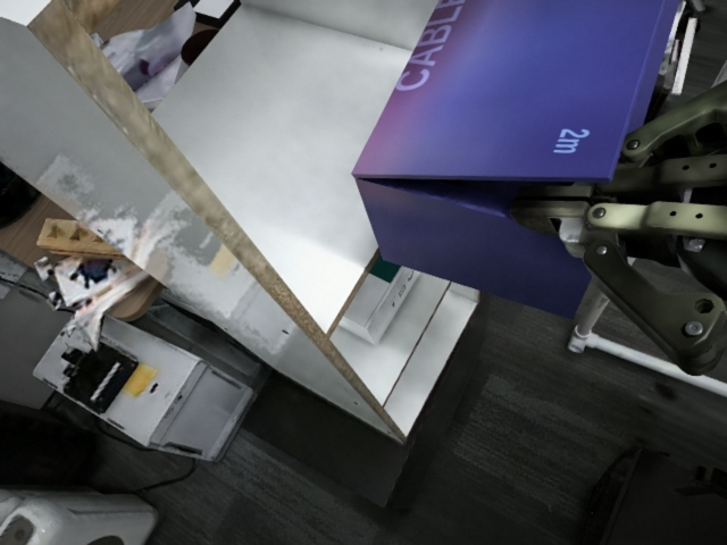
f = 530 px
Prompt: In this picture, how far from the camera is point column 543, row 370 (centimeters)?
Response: 144 cm

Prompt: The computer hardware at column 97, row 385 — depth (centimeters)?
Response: 122 cm

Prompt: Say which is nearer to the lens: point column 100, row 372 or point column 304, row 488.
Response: point column 100, row 372

